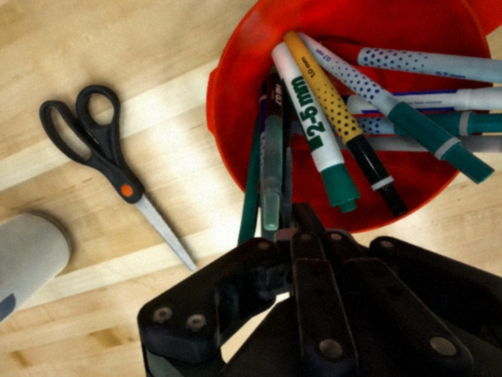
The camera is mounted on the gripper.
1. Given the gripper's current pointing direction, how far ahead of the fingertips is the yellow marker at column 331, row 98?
The approach depth from the fingertips to the yellow marker at column 331, row 98 is about 3.3 cm.
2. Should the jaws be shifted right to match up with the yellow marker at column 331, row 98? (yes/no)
Yes.
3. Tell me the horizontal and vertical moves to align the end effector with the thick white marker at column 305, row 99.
To line the gripper up with the thick white marker at column 305, row 99, it should move 0.9 cm right and 6.1 cm up.
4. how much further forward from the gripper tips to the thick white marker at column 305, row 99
Looking down the gripper's axis, the fingertips are behind the thick white marker at column 305, row 99 by 4.5 cm.
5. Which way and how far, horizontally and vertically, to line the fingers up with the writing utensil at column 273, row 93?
Getting the TCP in line with the writing utensil takes 1.1 cm left and 6.4 cm up.
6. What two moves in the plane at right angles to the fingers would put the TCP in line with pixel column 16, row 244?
Pointing the fingers straight at pixel column 16, row 244 calls for a shift of 22.1 cm left and 5.9 cm down.
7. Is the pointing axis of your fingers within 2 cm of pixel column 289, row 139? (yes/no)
No.
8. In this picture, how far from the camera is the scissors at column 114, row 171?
The camera sees the scissors at column 114, row 171 at a depth of 25.9 cm.
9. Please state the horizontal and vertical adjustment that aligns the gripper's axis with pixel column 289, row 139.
To line the gripper up with pixel column 289, row 139 in its own frame, it should move 0.1 cm left and 3.6 cm up.
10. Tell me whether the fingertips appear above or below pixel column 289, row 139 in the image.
In the image, the fingertips are below pixel column 289, row 139.
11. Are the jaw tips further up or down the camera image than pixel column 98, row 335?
The jaw tips are further up in the camera image.
